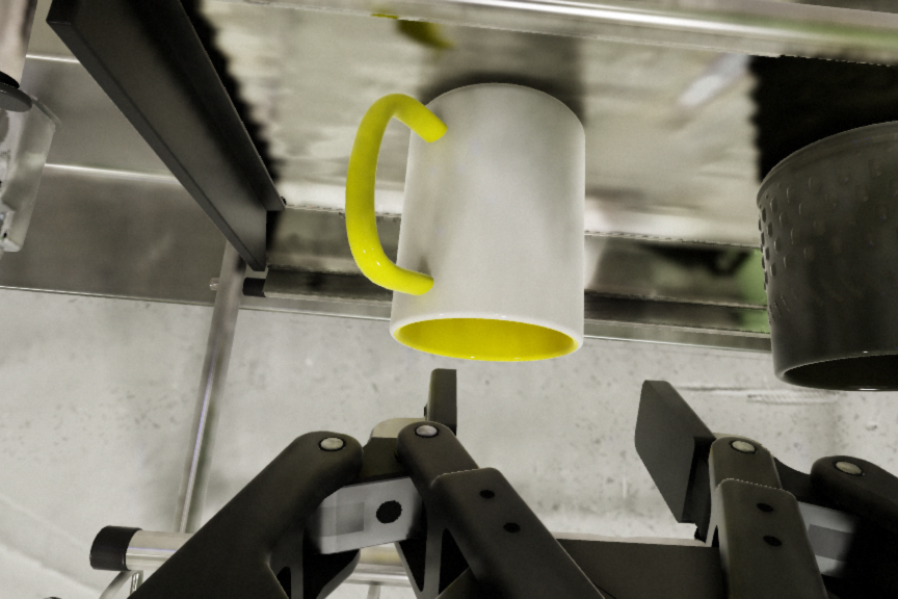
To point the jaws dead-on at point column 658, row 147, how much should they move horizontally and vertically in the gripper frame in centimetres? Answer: Move 7.1 cm to the right and 7.1 cm up to align with point column 658, row 147.
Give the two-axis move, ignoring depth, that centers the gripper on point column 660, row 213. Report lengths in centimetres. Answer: 9.5 cm to the right and 3.2 cm up, then it's aligned.
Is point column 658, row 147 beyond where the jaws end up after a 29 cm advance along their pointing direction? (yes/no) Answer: no
